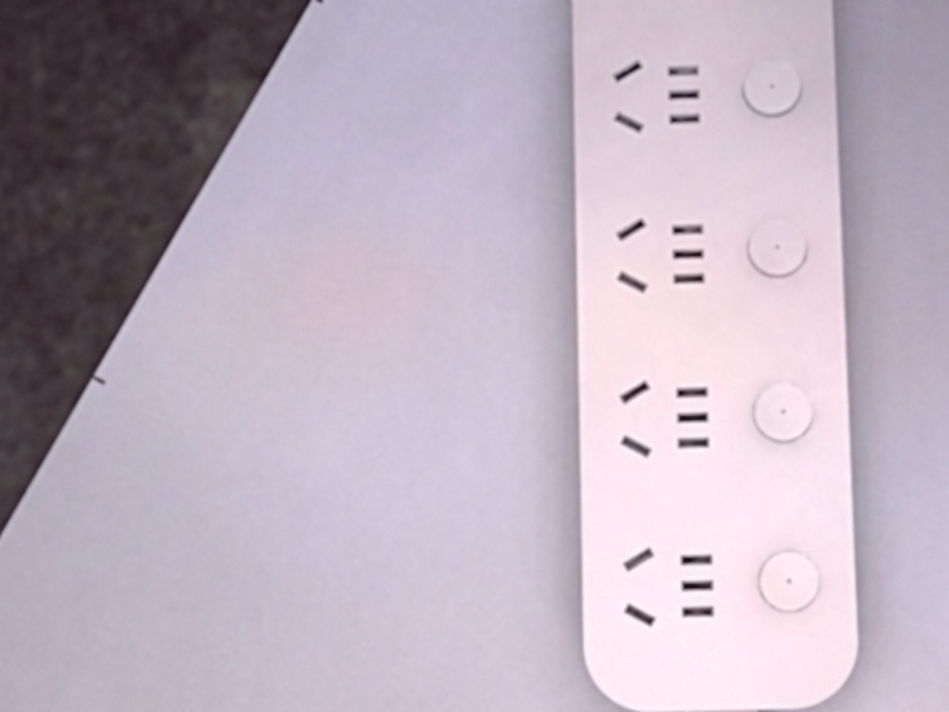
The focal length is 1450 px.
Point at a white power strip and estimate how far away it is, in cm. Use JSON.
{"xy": [725, 320], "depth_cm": 36.4}
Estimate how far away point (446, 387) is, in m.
0.396
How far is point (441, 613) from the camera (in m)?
0.388
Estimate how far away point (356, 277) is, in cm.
40.0
